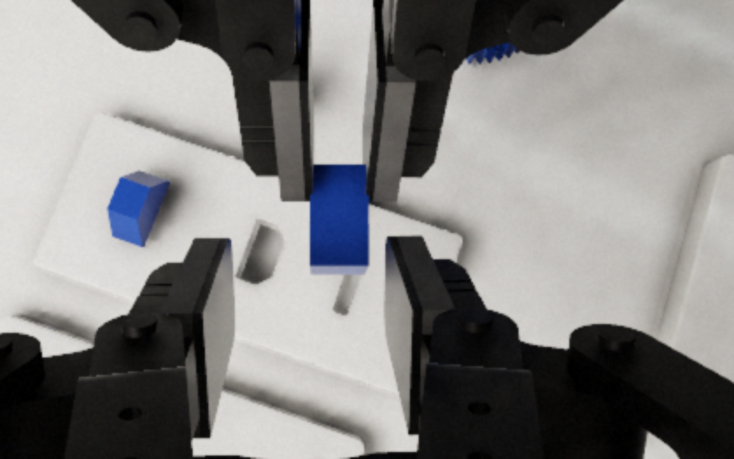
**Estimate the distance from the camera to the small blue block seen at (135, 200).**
That's 0.214 metres.

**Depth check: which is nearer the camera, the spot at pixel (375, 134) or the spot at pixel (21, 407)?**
The spot at pixel (21, 407) is in front.

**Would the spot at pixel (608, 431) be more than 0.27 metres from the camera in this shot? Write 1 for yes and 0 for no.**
0

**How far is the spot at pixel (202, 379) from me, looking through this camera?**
Looks like 0.122 metres.

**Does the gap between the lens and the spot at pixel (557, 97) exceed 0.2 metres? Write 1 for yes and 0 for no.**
1

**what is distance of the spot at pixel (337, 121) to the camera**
Roughly 0.247 metres from the viewpoint.

